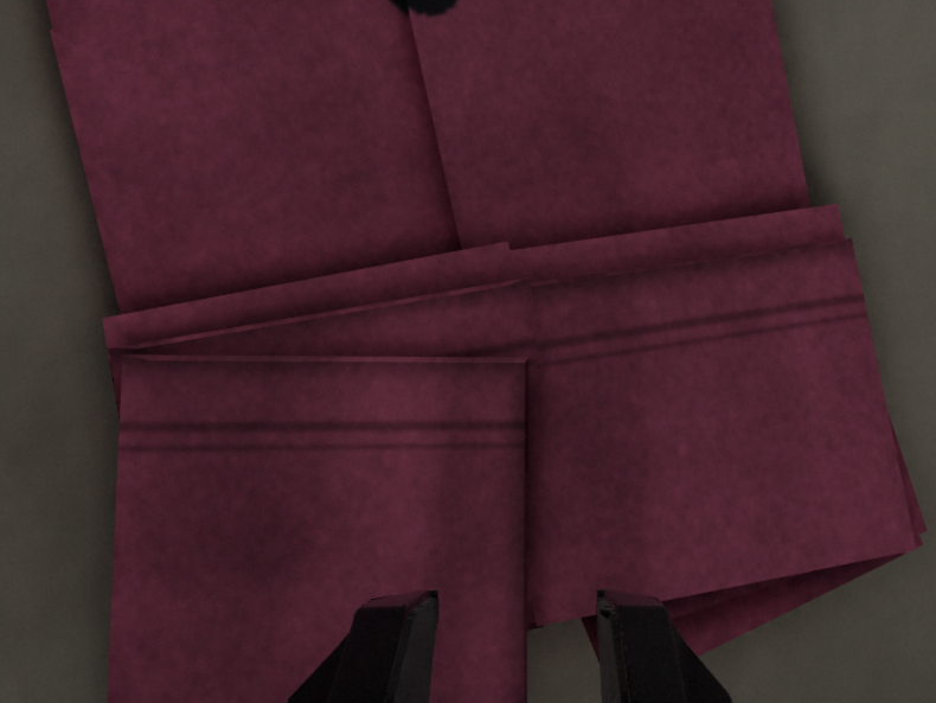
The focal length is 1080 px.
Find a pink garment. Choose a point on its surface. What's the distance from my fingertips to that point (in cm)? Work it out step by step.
Where the fingertips would meet: pixel (518, 601), depth ≈ 18.8 cm
Pink garment: pixel (337, 330), depth ≈ 23.4 cm
Forward = object depth - fingertip depth = 23.4 - 18.8 = 4.6 cm
Right of the fingertips ≈ -4.1 cm
Down from the fingertips ≈ -4.5 cm
Total distance = √(forward² + right² + down²) = √(4.6² + (-4.1)² + (-4.5)²) = 7.6 cm
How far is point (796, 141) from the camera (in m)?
0.276
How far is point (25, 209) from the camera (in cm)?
24.9
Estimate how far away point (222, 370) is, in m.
0.224
